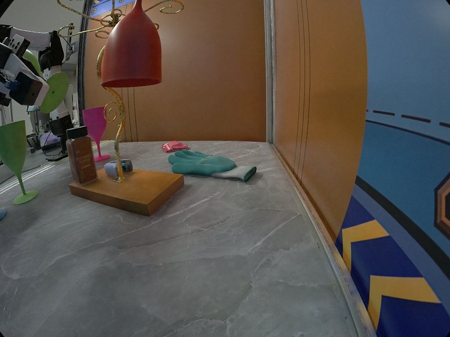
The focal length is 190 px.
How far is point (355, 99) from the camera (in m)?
0.183
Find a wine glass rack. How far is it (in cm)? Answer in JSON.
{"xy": [155, 190], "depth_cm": 28.3}
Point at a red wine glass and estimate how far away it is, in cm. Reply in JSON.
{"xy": [124, 52], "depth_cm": 16.6}
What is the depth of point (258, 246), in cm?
20.0
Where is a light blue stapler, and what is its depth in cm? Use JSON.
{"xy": [113, 171], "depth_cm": 31.7}
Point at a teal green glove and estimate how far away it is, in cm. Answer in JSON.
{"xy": [181, 166], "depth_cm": 39.9}
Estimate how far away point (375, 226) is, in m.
0.141
